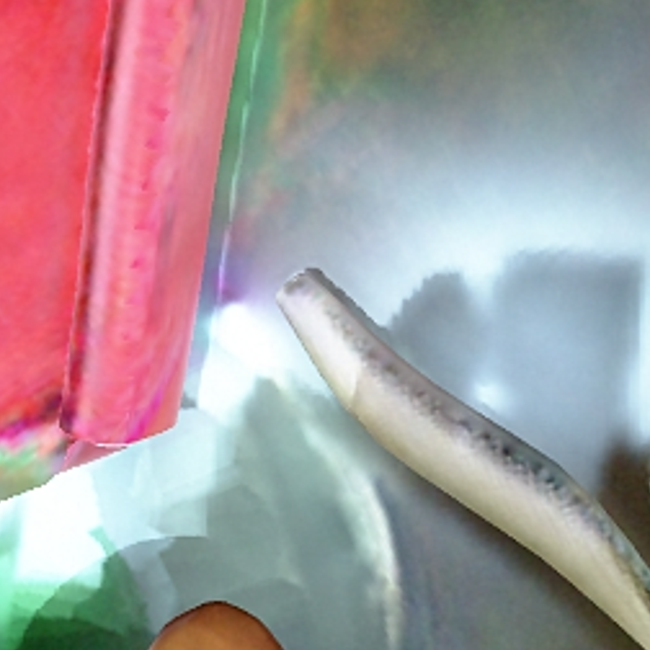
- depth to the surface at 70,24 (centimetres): 16.8
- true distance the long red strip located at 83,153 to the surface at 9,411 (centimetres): 5.7
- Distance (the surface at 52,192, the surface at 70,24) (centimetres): 3.1
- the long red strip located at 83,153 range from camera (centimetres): 17.2
